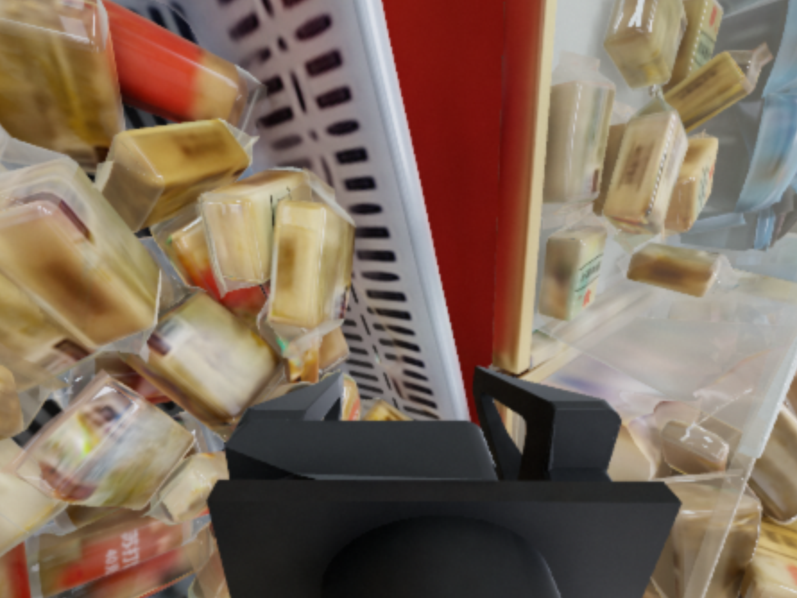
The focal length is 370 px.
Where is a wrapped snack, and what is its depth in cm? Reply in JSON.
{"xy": [307, 239], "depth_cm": 19.5}
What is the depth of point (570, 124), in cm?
22.2
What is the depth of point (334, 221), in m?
0.203
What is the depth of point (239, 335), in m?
0.216
